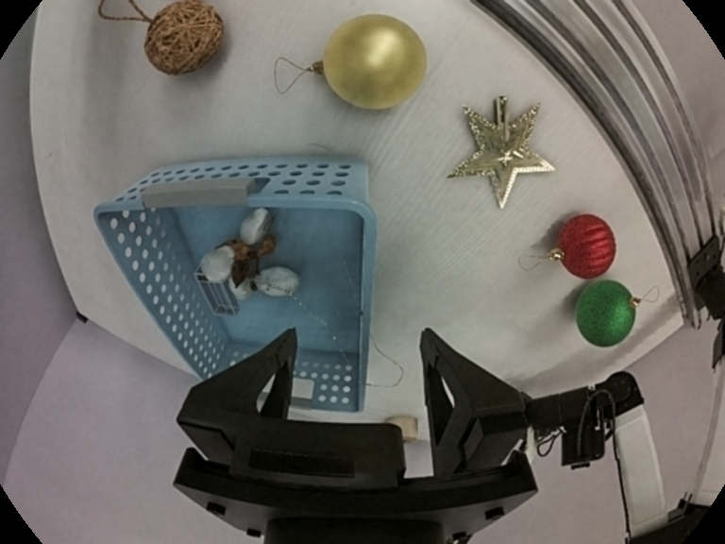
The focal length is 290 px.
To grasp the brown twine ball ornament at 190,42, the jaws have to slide left.
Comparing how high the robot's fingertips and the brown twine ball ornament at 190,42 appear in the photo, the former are lower.
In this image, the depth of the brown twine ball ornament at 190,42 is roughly 10.9cm.
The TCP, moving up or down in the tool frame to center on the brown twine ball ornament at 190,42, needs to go 17.1cm up.
